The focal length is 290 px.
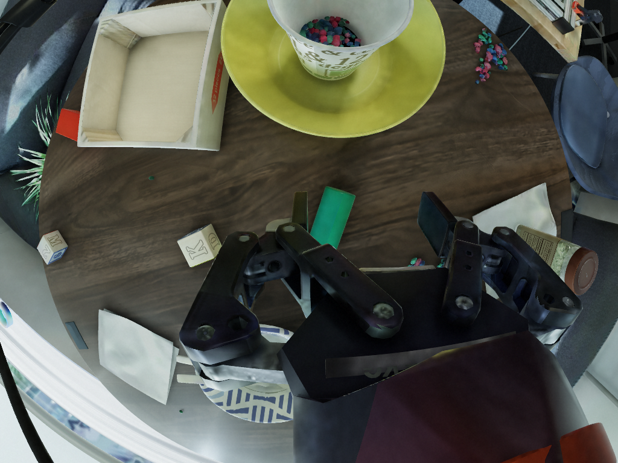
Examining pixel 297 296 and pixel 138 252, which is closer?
pixel 297 296

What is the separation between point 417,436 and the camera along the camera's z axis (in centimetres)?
3.3

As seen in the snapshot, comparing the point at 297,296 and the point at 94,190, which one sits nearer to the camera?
the point at 297,296

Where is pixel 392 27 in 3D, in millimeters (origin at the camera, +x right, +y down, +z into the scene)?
(56, -137, 151)

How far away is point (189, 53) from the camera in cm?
23.2

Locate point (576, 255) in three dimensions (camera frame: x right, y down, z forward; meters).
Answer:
(0.241, 0.022, 0.175)

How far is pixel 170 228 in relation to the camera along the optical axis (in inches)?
11.00

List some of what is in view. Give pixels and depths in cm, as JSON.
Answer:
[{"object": "cream wooden cube", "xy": [208, 241], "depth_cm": 25.6}, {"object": "wooden box", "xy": [159, 95], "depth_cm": 24.2}, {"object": "green cylinder block", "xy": [323, 230], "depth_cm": 25.0}, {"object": "white napkin", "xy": [156, 354], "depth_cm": 31.0}, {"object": "potted plant", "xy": [41, 163], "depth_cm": 68.1}]

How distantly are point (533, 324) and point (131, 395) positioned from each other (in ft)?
1.68

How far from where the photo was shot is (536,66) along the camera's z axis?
1111 mm

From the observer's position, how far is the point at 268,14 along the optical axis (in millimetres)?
203

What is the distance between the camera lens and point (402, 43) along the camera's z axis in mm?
213

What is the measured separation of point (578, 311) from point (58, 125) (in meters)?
0.44

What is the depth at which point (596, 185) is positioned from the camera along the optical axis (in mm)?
878

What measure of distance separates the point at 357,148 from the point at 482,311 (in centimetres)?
21.0

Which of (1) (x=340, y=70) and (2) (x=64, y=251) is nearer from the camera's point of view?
(1) (x=340, y=70)

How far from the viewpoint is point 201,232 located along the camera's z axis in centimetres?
25.0

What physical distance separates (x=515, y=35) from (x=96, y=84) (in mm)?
1940
